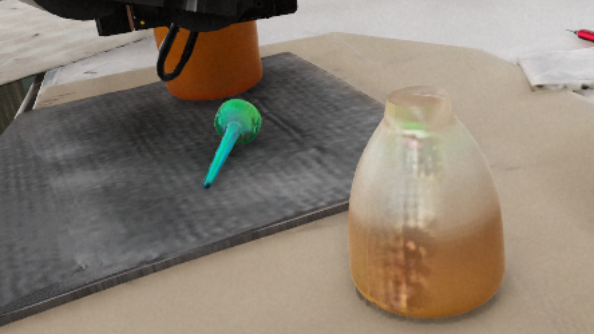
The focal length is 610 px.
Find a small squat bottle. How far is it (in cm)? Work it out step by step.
Location: (408, 187)
Edges: (426, 85), (426, 317)
Apparent size = 317 - 85 = 232 px
Physical size: about 9.4 cm
Depth = focal length * physical size / apparent size = 610 * 9.4 / 232 = 24.7 cm
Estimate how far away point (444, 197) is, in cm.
23.3
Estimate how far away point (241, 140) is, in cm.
43.1
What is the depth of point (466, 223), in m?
0.236
